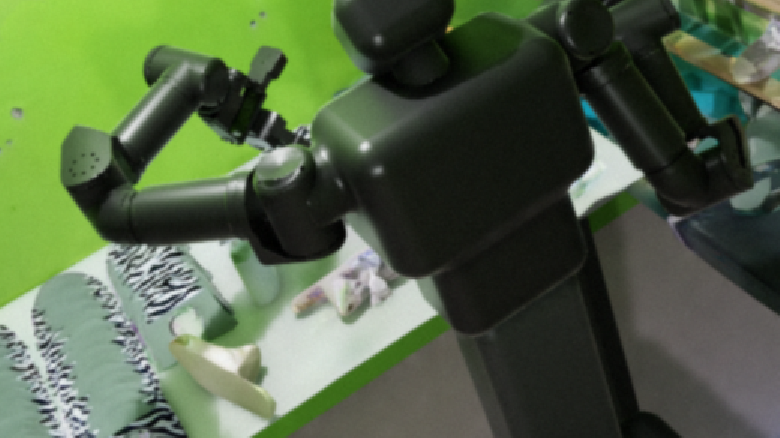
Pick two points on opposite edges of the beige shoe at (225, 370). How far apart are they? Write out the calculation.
Actual span ≈ 8.5 cm
Endpoints: (214, 394), (237, 348)
Span in pixels = √((237 − 214)² + (394 − 348)²) = 51 px
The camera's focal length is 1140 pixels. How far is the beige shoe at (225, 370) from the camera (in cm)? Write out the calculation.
Depth = focal length × actual span / span in pixels = 1140 × 8.5 / 51 = 190.0 cm
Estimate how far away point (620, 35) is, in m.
1.71
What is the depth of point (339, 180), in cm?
145.5
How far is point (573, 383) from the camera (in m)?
1.74
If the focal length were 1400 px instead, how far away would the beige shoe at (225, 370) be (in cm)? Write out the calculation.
Depth = focal length × actual span / span in pixels = 1400 × 8.5 / 51 = 233.3 cm
